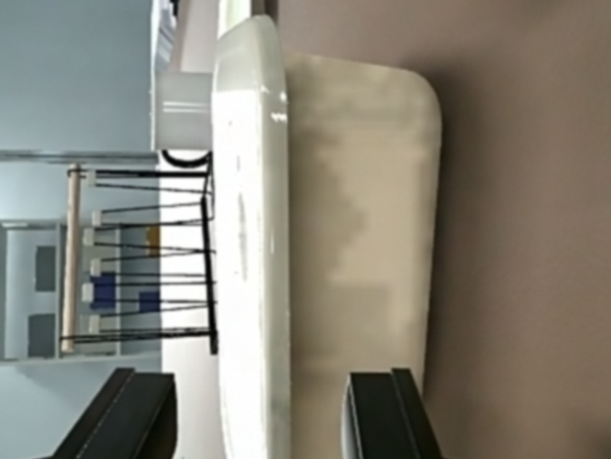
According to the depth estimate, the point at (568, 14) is 17.5 centimetres from the camera.
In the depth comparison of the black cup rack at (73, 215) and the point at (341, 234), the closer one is the point at (341, 234).
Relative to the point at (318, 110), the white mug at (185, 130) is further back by 50.6 centimetres.
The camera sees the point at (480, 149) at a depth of 22.0 centimetres.
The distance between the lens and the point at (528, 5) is 19.3 centimetres.
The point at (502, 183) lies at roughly 20.8 centimetres from the camera.
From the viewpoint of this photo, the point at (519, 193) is 19.9 centimetres away.
